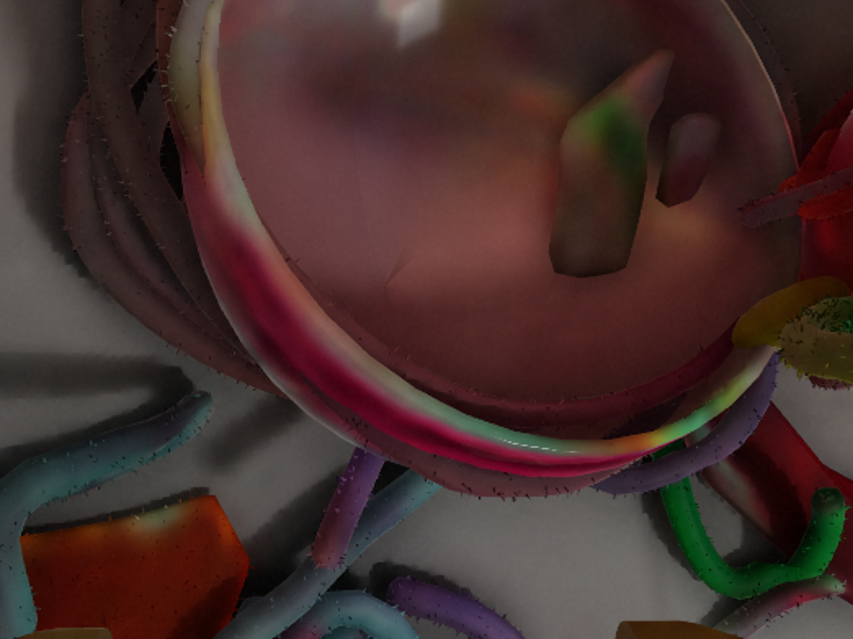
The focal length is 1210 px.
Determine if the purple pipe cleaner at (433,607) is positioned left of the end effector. no
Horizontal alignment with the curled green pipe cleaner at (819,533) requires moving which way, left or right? right
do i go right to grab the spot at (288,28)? no
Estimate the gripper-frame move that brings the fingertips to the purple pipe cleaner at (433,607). 1.4 cm to the right, 7.9 cm down and 9.0 cm forward
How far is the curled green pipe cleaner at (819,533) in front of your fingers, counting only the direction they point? 10.2 cm
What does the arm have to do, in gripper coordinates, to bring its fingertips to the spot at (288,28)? 1.1 cm to the left, 1.3 cm up and 12.9 cm forward
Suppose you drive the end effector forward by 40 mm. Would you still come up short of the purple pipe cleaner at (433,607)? yes
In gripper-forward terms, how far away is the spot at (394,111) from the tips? 13.6 cm
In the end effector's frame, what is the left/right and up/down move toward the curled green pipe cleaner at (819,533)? 8.5 cm to the right and 7.3 cm down
